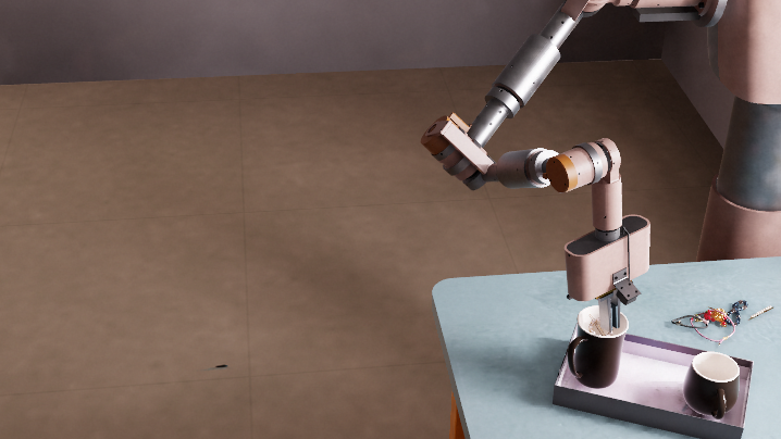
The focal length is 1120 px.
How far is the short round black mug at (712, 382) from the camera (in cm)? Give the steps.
Physical size ≈ 10.0 cm
Endpoints: (701, 413), (723, 354)
Size in the image = √((723 − 701)² + (413 − 354)²) = 63 px
Distance from the camera = focal length × physical size / size in the image = 1120 × 10.0 / 63 = 177.8 cm
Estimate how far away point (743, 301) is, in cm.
199.1
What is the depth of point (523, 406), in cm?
176.3
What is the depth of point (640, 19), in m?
1.915
